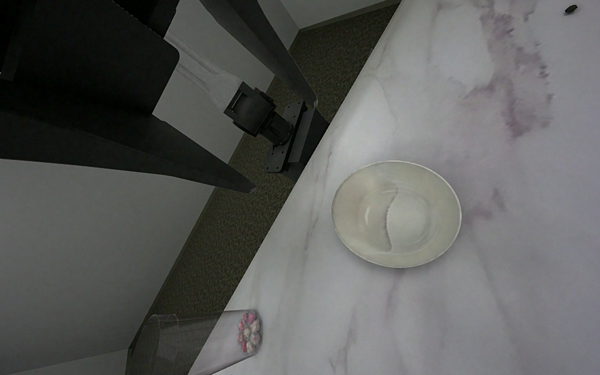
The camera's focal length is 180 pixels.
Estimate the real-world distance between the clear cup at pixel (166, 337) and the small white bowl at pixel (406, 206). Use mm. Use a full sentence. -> The Euclidean distance from the clear cup at pixel (166, 337) to the small white bowl at pixel (406, 206) measures 320 millimeters.
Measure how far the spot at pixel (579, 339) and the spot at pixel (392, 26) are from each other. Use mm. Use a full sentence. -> distance from the spot at pixel (579, 339) to the spot at pixel (392, 26) is roughly 473 millimeters
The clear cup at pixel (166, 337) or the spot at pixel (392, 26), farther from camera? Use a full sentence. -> Of the clear cup at pixel (166, 337) and the spot at pixel (392, 26), the one sitting further away is the spot at pixel (392, 26).
